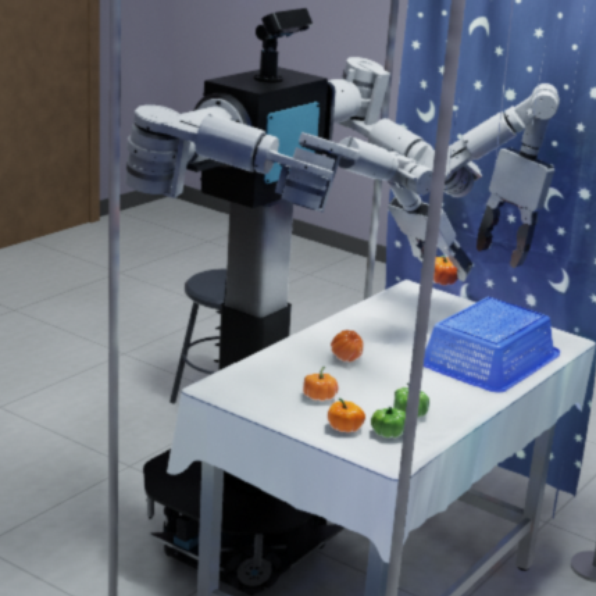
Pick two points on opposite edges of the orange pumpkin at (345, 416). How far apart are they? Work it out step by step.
Real size: about 8.2 cm
Edges: (329, 408), (362, 425)
Apparent size = sqrt((362 - 329)^2 + (425 - 408)^2) = 37 px
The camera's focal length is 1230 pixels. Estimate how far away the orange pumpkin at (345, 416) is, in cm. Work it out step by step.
Distance from the camera = focal length * real size / apparent size = 1230 * 8.2 / 37 = 272.6 cm
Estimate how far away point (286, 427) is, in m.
2.728
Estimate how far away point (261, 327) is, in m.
3.187
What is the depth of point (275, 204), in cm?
309.2
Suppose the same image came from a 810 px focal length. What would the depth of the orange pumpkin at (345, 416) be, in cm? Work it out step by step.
Distance from the camera = focal length * real size / apparent size = 810 * 8.2 / 37 = 179.5 cm
